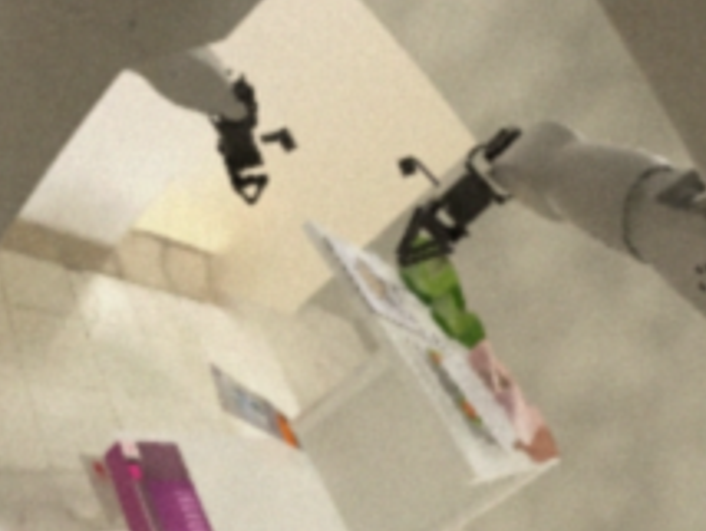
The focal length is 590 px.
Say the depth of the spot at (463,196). 785 mm
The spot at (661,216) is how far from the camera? 430 mm
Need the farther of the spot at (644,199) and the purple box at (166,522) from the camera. the purple box at (166,522)
